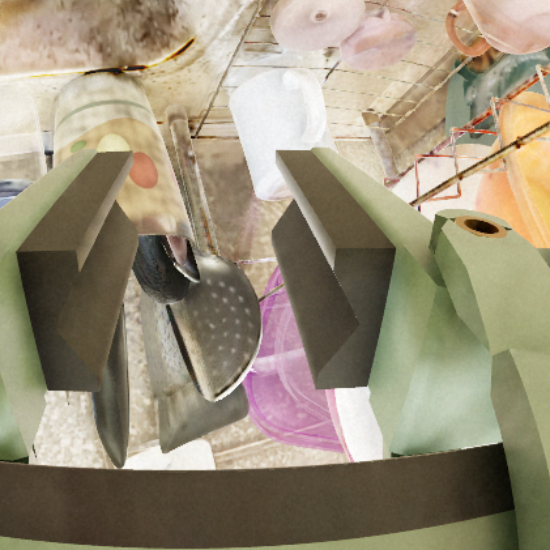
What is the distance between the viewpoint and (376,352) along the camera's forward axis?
2.46 inches

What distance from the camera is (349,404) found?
254 mm

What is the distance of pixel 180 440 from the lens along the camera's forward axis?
14.49 inches

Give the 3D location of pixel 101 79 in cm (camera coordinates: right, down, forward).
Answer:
(-14.3, -16.7, 36.4)

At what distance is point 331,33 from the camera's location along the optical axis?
0.347 m

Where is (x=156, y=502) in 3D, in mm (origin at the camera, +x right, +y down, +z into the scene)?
(-6, 12, 22)

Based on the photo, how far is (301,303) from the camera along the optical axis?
77 mm

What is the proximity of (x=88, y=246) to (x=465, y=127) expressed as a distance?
232 mm

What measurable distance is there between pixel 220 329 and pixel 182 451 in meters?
0.127

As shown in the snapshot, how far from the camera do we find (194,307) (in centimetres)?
37.6

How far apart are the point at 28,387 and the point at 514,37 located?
1.191 ft

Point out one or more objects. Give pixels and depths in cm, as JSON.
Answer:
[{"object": "skimmer", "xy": [213, 329], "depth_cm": 36.8}, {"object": "pink lid", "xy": [370, 52], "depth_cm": 38.4}]

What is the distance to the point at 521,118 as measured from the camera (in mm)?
224

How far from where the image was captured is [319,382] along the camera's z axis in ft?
0.210

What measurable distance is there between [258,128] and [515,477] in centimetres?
39.7
